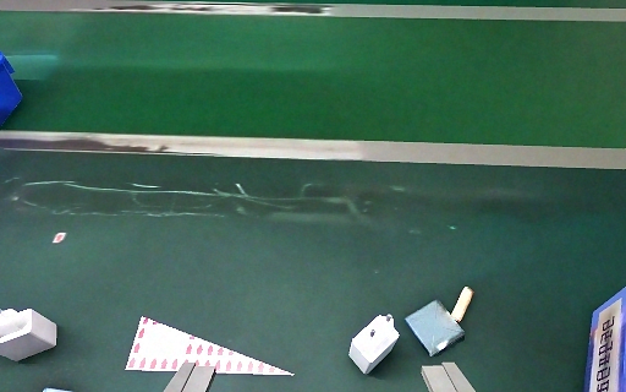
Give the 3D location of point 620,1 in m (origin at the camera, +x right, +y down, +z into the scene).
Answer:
(0.705, -0.444, 0.830)

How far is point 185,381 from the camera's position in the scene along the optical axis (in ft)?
0.400

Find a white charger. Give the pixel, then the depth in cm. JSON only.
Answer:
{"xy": [25, 331], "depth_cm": 32.8}

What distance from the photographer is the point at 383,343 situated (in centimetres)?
31.9

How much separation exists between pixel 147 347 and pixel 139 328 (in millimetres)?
22

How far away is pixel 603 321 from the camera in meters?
0.348

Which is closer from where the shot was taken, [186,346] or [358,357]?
[358,357]

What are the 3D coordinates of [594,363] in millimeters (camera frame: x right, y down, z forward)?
(258, 153, 332)

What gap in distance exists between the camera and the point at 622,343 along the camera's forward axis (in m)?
0.303

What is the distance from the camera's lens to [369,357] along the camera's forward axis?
1.025 ft

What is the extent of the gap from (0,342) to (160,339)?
0.133m

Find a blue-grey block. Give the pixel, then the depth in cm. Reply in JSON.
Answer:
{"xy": [437, 322], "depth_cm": 36.6}

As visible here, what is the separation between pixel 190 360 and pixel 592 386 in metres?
0.367

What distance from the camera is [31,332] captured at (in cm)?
33.0

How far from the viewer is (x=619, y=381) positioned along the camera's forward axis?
0.286m

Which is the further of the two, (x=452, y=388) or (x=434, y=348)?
(x=434, y=348)

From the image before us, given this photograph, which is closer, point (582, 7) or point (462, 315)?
point (462, 315)

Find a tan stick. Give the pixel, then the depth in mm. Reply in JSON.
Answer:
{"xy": [465, 301], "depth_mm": 382}

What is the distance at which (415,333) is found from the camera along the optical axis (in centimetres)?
36.2

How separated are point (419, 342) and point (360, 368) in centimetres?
6.6
